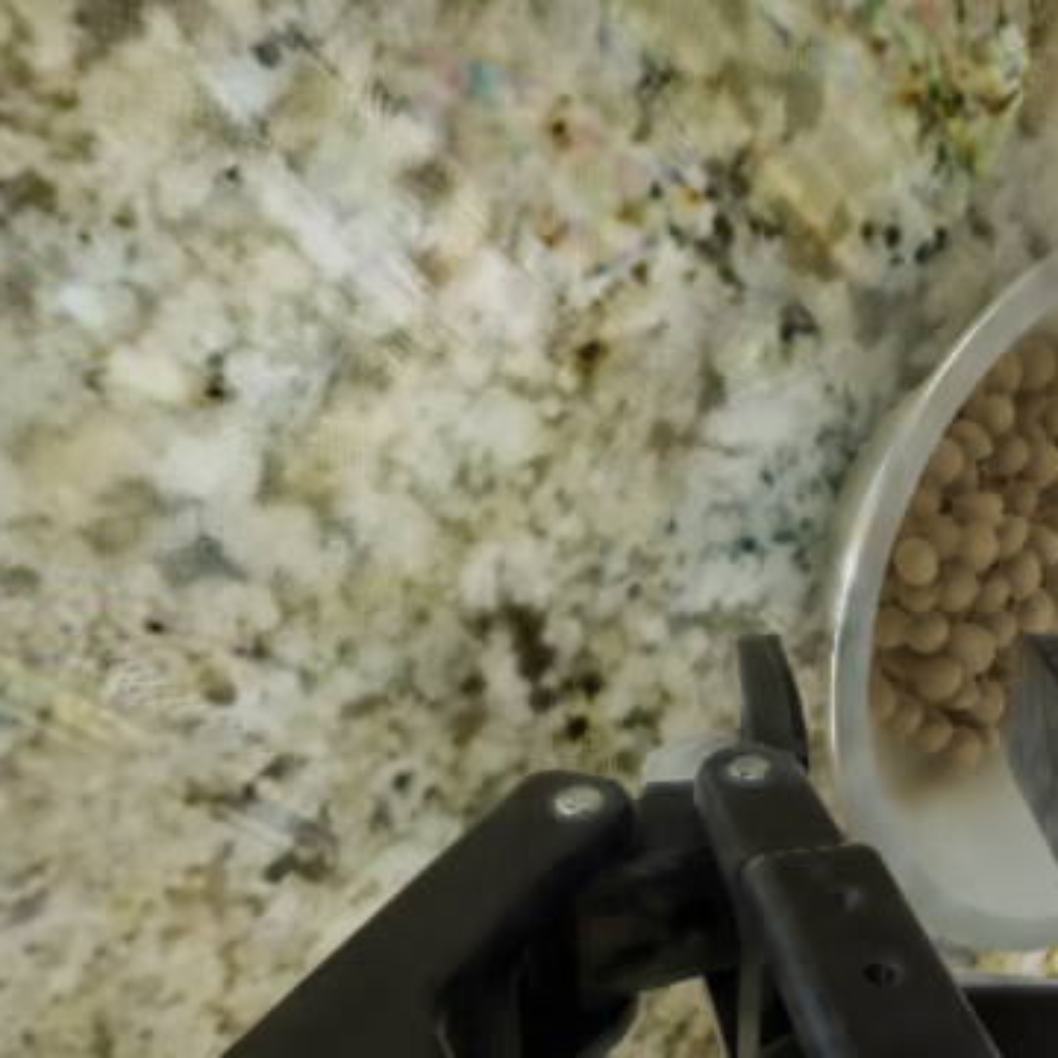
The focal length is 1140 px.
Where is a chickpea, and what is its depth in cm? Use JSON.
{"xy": [962, 718], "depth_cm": 24.5}
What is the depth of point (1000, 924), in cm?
21.3
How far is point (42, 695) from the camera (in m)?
0.165
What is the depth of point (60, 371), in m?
0.156
